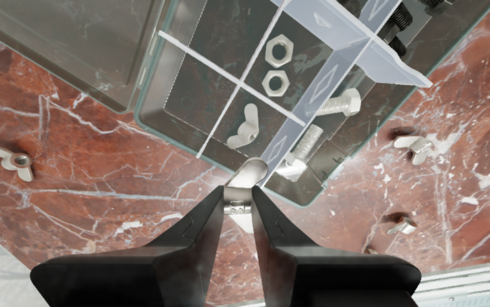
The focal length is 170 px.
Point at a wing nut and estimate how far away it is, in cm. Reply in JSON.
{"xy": [236, 208], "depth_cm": 9.8}
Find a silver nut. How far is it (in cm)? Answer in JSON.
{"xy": [265, 83], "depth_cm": 16.9}
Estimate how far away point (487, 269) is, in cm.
30.0
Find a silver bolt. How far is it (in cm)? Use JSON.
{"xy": [344, 102], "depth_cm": 17.0}
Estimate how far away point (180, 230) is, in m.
0.066
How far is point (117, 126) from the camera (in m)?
0.201
